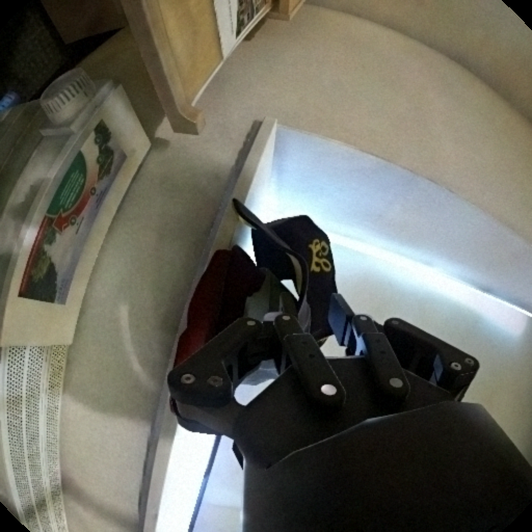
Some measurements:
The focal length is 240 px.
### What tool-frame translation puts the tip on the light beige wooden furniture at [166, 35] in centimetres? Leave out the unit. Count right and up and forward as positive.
-11.0, 21.6, 1.1

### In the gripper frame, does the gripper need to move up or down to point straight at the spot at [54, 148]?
up

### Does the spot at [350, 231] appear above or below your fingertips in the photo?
above

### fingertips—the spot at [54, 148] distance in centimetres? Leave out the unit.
29.6

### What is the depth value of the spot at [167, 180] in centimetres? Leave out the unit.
30.3

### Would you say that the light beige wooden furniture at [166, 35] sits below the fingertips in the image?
no

